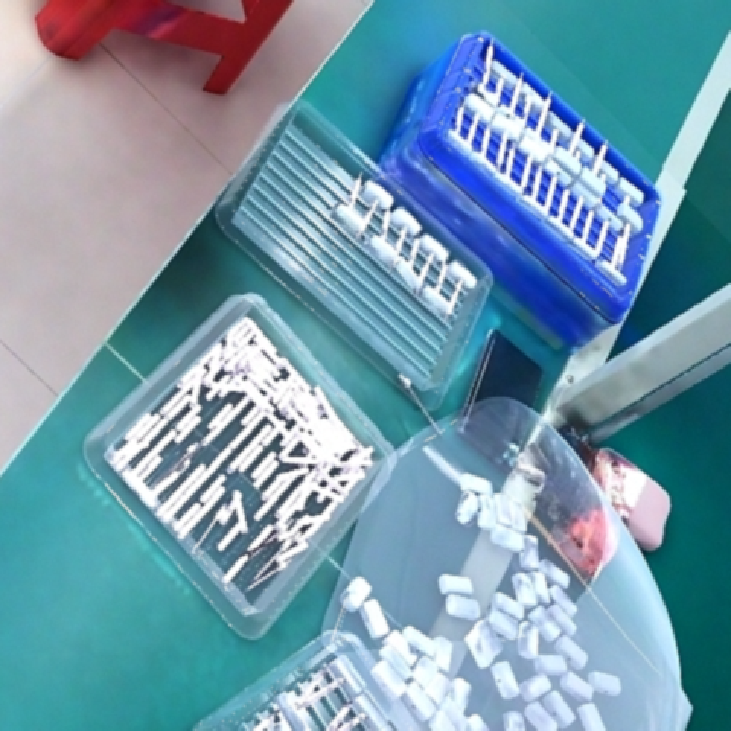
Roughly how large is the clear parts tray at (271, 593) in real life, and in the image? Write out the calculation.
Physical size ≈ 22.3 cm
Edges: (158, 367), (330, 553)
Apparent size = √((330 - 158)² + (553 - 367)²) = 253 px
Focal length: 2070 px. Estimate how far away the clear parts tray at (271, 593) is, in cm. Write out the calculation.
Depth = focal length × physical size / apparent size = 2070 × 22.3 / 253 = 182.5 cm
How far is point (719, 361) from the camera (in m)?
2.00
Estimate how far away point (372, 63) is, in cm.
224.8
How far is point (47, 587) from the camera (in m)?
1.65
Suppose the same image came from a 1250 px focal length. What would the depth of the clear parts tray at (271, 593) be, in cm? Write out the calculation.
Depth = focal length × physical size / apparent size = 1250 × 22.3 / 253 = 110.2 cm
